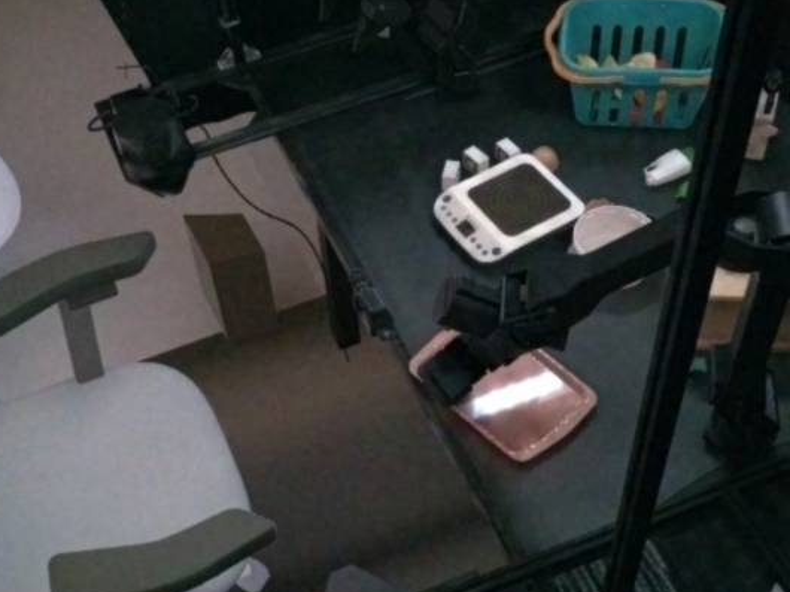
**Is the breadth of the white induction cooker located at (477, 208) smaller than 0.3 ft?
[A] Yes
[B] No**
[B]

